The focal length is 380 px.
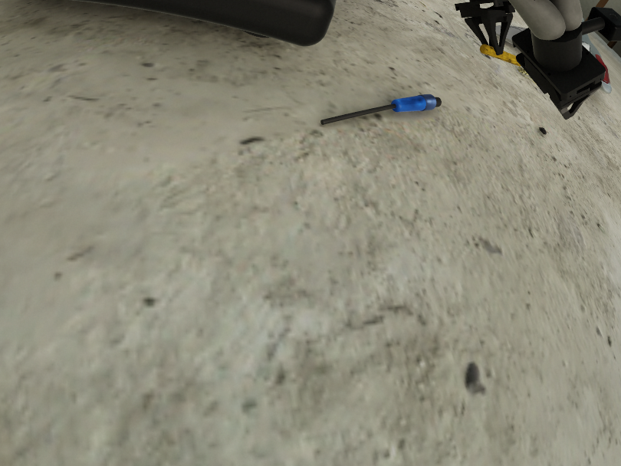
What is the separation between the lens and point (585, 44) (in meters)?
0.71

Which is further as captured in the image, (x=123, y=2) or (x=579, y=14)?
(x=123, y=2)

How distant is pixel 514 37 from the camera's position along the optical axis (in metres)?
0.35

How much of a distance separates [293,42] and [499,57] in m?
0.42

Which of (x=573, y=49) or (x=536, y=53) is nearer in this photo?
(x=573, y=49)

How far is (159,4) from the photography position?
12.89 inches

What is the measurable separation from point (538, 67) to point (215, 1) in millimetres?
347

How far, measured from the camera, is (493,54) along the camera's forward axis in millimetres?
554

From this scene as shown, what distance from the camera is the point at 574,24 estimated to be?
26.0 centimetres

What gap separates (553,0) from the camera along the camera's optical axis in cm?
25.9

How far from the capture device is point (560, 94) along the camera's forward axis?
0.32 metres

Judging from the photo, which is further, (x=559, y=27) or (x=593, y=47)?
(x=593, y=47)

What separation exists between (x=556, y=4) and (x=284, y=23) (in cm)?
27.3

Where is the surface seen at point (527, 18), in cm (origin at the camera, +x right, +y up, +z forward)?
(20.5, 20.3, 27.5)

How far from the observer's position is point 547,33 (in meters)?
0.27

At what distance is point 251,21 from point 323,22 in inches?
2.89

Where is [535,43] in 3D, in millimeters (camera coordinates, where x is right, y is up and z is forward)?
(230, 194, 304)
